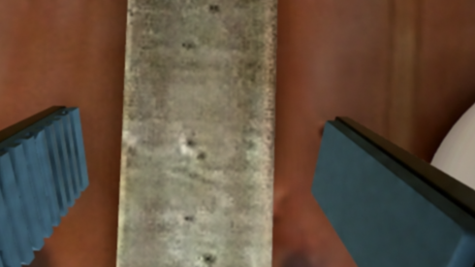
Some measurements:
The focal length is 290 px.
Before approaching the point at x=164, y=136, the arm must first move 1 cm to the left and 0 cm up.
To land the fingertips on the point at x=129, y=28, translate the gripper 2 cm to the left, 3 cm up and 2 cm forward.
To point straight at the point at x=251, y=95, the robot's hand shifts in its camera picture up.
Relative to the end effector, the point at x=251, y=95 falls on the right.
